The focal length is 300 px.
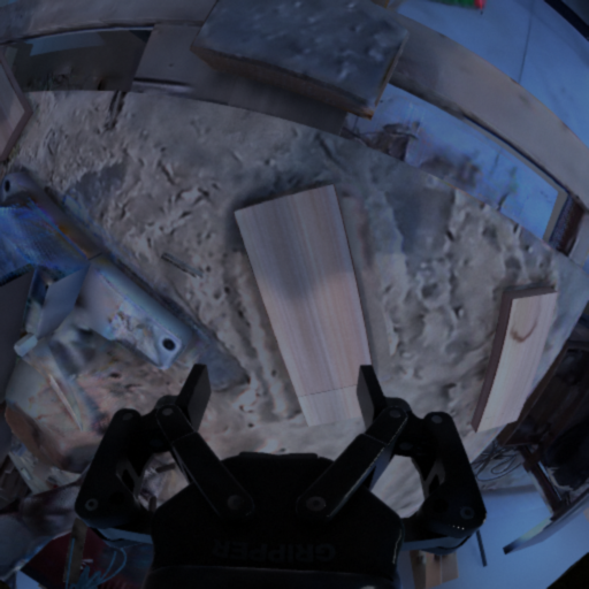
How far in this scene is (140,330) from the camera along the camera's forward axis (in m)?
0.250

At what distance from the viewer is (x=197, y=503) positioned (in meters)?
0.078

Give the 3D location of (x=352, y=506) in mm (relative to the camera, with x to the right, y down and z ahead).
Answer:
(19, 69, 79)

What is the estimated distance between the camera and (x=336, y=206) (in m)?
0.205

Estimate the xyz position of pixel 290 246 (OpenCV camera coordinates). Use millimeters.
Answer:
(-3, -35, 218)

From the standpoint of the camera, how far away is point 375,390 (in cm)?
13.7

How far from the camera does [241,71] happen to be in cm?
18.4

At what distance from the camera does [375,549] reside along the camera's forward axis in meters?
0.063

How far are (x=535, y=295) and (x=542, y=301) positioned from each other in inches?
0.59

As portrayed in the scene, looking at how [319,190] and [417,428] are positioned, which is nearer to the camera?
[417,428]

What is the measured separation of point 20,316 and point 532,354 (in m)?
0.537

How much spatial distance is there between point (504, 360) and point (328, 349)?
0.207m

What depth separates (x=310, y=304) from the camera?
0.235 meters

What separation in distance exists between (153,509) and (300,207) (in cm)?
37.2

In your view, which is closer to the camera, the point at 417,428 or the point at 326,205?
the point at 417,428

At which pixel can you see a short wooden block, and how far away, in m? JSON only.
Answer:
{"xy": [522, 320], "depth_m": 0.250}

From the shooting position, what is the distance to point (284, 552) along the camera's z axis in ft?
0.208

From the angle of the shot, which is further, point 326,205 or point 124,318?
point 124,318
